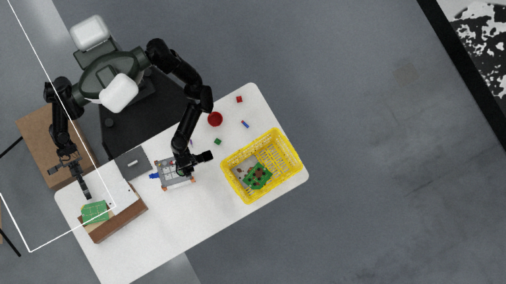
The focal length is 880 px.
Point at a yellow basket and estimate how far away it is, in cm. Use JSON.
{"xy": [250, 198], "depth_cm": 444.9}
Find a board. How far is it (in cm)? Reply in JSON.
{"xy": [263, 175], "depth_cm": 451.0}
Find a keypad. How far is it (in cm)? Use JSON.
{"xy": [164, 162], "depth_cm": 437.7}
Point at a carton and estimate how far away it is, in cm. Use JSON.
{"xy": [114, 221], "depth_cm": 436.3}
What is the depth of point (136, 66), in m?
3.791
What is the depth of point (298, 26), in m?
5.327
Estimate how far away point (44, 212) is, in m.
5.157
